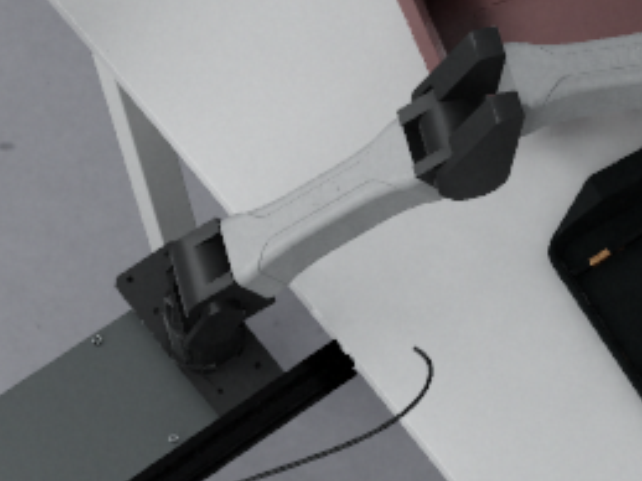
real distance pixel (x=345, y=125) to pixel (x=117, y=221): 3 ft
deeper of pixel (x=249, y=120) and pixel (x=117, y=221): pixel (x=117, y=221)
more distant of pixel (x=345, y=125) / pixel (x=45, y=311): pixel (x=45, y=311)
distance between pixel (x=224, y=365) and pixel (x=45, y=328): 3 ft
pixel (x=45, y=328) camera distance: 16 ft
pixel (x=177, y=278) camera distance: 12 ft
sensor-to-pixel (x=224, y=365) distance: 13 ft
